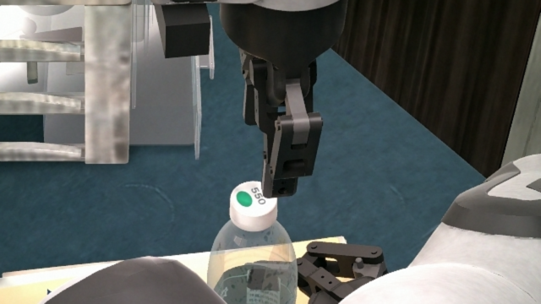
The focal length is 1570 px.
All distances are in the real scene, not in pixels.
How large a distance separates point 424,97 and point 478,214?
3.670 feet

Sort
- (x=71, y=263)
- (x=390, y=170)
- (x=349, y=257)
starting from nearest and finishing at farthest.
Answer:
(x=349, y=257) → (x=71, y=263) → (x=390, y=170)

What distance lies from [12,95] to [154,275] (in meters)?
0.738

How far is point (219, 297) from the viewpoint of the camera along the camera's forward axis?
2.045ft

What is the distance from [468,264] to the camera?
0.721 metres

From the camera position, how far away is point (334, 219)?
1.346 meters

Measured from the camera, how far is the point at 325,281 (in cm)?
112.4

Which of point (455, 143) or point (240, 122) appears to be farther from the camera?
point (455, 143)

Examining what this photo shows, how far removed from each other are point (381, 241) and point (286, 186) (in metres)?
0.356

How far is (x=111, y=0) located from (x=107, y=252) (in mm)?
216

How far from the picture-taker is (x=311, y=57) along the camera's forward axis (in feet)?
3.004

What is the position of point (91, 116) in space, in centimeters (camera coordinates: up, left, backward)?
(3.0, 15.2, -133.2)

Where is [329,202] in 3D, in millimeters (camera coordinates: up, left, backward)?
(-44, -51, -1359)

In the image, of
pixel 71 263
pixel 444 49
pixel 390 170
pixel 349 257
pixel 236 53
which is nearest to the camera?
pixel 349 257

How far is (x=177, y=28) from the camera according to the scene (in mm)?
864

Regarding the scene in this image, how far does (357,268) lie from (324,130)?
0.292 m

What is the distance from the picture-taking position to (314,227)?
1.338 m

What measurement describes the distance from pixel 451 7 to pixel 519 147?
0.174 metres

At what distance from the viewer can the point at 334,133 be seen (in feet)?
4.639

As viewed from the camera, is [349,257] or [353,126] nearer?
[349,257]

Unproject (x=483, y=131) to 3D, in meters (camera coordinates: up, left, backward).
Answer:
(0.024, -0.246, -1.807)

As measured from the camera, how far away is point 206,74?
4.782ft

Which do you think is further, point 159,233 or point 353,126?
point 353,126
